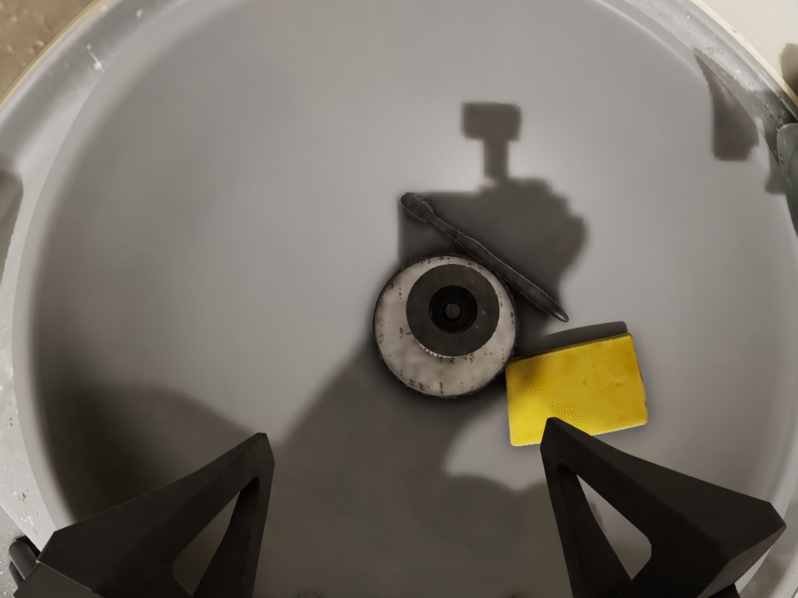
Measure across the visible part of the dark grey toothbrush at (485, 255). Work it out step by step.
Real span ≈ 18.1 cm
Opposite edges: (401, 196), (564, 311)
Span in pixels = √((564 − 401)² + (311 − 196)²) = 199 px
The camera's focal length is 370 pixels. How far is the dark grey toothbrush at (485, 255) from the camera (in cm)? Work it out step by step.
Distance from the camera = focal length × real span / span in pixels = 370 × 18.1 / 199 = 33.7 cm
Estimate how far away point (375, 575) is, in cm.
21.9
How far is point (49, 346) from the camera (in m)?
0.150
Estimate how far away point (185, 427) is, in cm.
23.0
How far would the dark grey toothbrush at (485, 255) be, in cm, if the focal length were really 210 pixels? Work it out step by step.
Distance from the camera = focal length × real span / span in pixels = 210 × 18.1 / 199 = 19.1 cm
